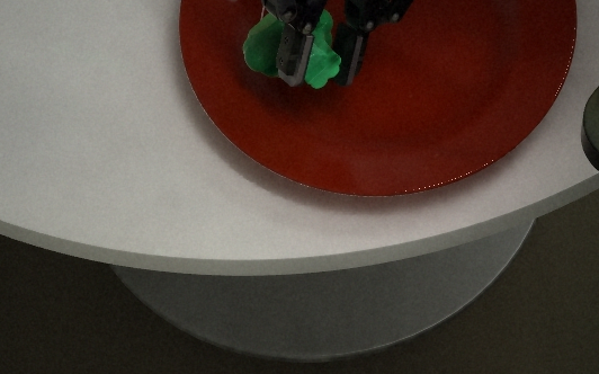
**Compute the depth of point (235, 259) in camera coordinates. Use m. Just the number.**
1.38

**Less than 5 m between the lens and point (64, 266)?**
Yes.

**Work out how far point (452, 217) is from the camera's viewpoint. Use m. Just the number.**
1.38

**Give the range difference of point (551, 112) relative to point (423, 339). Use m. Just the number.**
-0.72

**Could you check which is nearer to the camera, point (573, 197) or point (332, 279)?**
point (573, 197)

